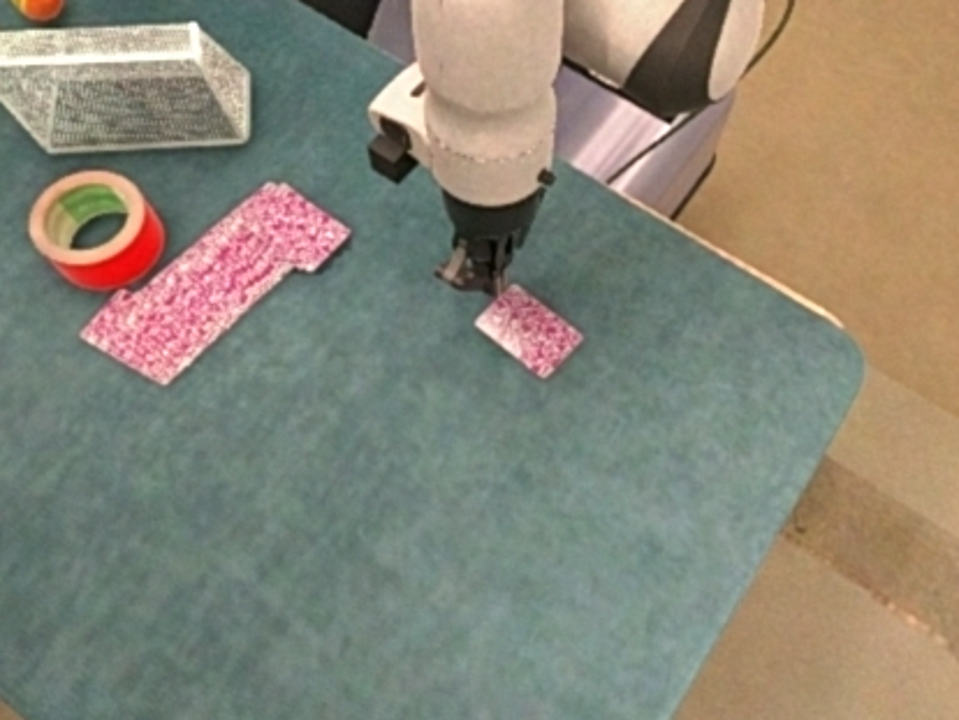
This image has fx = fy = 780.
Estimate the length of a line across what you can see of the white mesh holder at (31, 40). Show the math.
Real size ≈ 12.2 cm
Opposite edges: (107, 28), (112, 150)
Size in pixels = √((112 − 107)² + (150 − 28)²) = 122 px
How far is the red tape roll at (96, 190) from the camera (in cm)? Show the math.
Real size ≈ 9.9 cm
Opposite edges: (59, 268), (137, 190)
Size in pixels = √((137 − 59)² + (268 − 190)²) = 110 px
Distance = focal length × real size ÷ size in pixels = 780 × 9.9 ÷ 110 = 70.2 cm
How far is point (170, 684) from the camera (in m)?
0.614
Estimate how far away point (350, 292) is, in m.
0.746
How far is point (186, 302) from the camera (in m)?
0.729
